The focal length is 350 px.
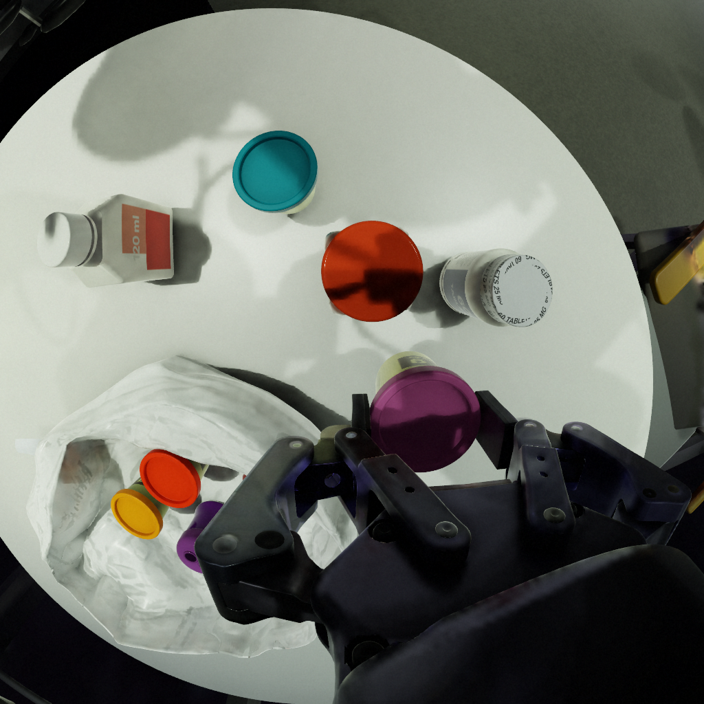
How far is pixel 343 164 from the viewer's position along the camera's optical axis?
230 millimetres

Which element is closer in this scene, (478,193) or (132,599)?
(478,193)

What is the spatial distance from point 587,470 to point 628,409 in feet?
0.872

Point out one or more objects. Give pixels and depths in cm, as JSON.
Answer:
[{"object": "white bottle", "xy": [128, 232], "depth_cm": 17.9}]

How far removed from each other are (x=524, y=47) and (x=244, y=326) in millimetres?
1296

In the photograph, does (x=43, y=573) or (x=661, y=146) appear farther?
(x=661, y=146)

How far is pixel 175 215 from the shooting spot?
0.776ft

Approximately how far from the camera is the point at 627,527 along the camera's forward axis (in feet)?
0.207

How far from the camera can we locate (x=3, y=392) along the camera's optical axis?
0.895 ft

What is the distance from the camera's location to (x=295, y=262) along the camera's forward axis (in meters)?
0.247

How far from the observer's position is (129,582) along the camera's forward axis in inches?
10.19

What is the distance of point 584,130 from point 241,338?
126.0 cm

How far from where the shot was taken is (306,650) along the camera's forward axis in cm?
36.1

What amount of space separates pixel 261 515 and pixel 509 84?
1251 millimetres

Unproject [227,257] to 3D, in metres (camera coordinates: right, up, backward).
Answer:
(-0.093, 0.070, -0.245)

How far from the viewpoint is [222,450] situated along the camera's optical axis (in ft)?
0.687

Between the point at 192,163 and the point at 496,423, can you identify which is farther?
the point at 192,163

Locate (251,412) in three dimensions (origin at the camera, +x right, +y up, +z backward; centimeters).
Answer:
(-6.2, -3.7, -20.8)
